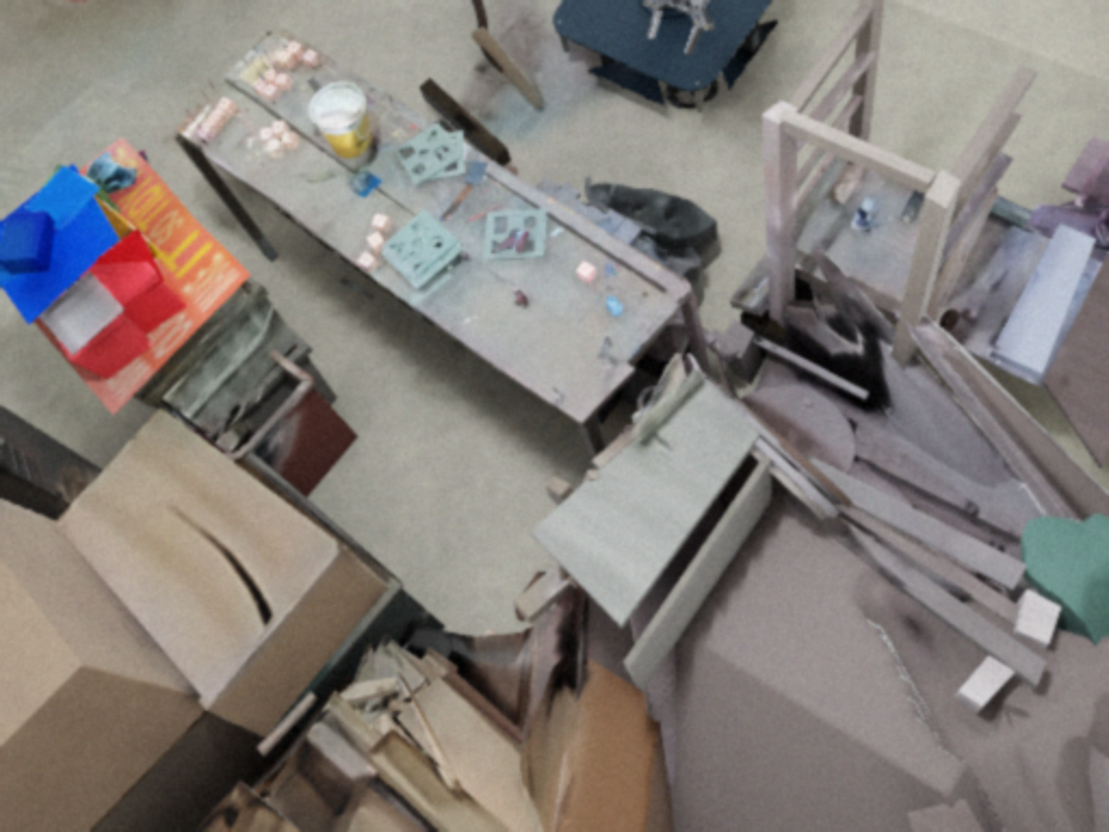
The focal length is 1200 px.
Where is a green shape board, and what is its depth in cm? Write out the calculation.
Pixel: (516, 224)
Endpoints: (485, 234), (545, 234)
Apparent size = 545 − 485 = 60 px
Real size ≈ 13.6 cm
Depth = focal length × real size / apparent size = 1200 × 13.6 / 60 = 272.0 cm
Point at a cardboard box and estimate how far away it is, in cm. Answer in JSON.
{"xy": [243, 646], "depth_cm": 237.7}
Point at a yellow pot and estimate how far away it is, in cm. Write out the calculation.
Pixel: (356, 146)
Endpoints: (331, 145), (370, 127)
Apparent size = √((370 − 331)² + (145 − 127)²) = 43 px
Real size ≈ 9.9 cm
Depth = focal length × real size / apparent size = 1200 × 9.9 / 43 = 276.3 cm
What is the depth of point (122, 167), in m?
2.766
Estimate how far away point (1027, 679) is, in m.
2.216
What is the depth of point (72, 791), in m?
2.221
